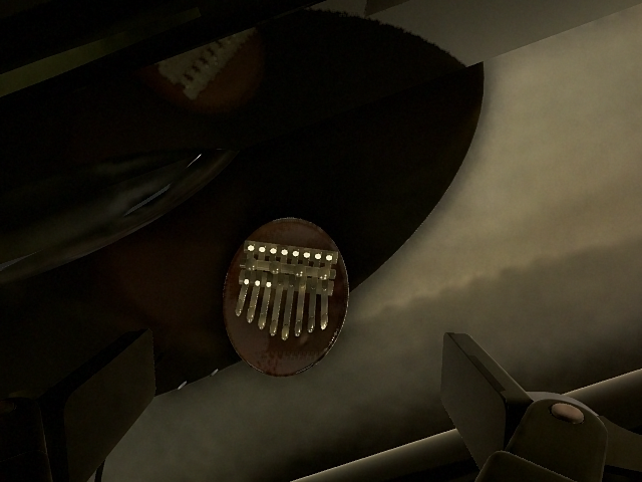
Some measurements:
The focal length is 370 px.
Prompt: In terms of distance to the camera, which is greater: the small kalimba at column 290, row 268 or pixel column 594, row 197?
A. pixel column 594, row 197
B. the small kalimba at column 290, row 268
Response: A. pixel column 594, row 197

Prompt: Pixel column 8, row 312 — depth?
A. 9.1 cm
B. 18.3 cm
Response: B. 18.3 cm

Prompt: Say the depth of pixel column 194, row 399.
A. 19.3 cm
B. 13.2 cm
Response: A. 19.3 cm

